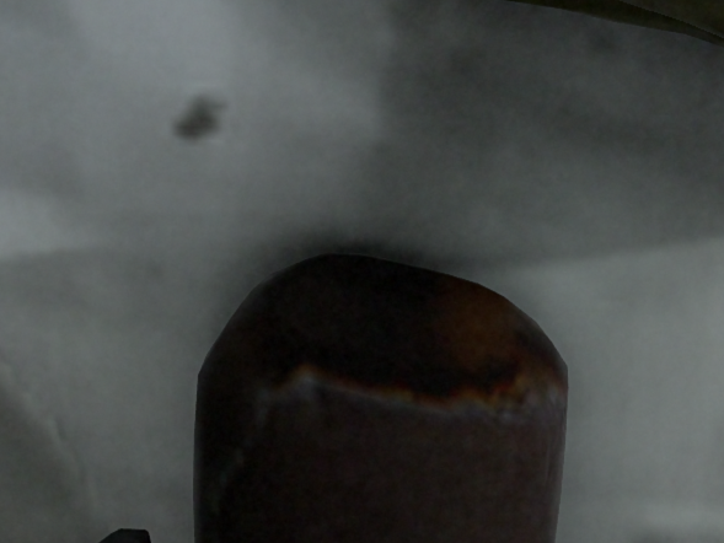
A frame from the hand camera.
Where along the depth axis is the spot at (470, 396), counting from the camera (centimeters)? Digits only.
9.4

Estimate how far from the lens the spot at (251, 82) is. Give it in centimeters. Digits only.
10.8

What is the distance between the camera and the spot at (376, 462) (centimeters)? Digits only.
9.4

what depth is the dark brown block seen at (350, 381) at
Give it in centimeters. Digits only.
9.4

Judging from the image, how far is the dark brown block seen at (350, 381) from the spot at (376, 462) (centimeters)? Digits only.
0.6

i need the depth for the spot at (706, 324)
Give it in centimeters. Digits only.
11.0

